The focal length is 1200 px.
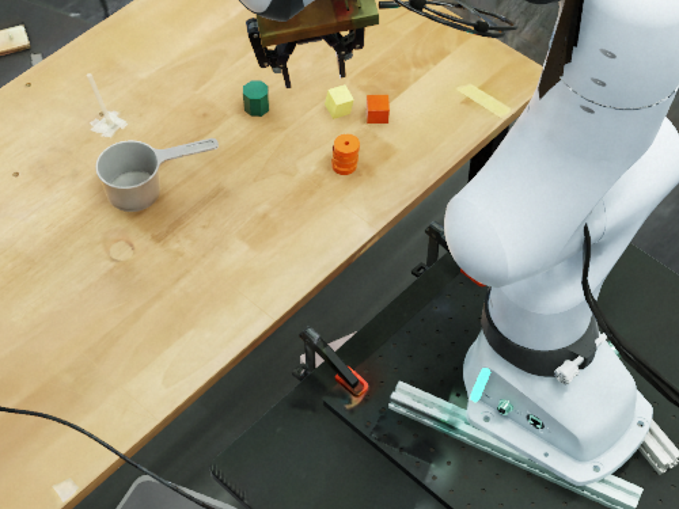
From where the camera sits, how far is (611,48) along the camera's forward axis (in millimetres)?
904

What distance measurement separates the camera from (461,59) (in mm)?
1853

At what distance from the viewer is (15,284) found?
1.61m

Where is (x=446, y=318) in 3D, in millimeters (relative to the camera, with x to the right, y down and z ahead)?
(132, 79, 1492)

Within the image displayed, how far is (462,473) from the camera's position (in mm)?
1364

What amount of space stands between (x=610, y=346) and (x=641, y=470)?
5.74 inches

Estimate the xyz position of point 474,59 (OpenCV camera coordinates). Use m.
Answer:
(0.208, -0.301, 1.853)

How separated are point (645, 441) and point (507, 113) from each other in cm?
60.8

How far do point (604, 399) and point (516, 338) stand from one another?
13.0 cm

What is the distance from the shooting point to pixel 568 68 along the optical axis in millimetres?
946

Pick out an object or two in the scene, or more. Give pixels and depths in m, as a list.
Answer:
- wooden peg board [8,42]: 2.211 m
- gray pot [120,178]: 1.713 m

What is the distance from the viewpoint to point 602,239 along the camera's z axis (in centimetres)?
114.0

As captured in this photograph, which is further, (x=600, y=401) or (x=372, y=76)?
(x=372, y=76)

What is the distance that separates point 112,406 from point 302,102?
1.846 ft

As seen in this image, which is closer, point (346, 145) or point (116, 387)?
point (116, 387)

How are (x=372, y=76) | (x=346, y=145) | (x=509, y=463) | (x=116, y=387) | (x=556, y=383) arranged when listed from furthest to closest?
(x=372, y=76) > (x=346, y=145) > (x=116, y=387) > (x=509, y=463) > (x=556, y=383)

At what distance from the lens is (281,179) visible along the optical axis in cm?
171.2

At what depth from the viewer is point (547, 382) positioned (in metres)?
1.29
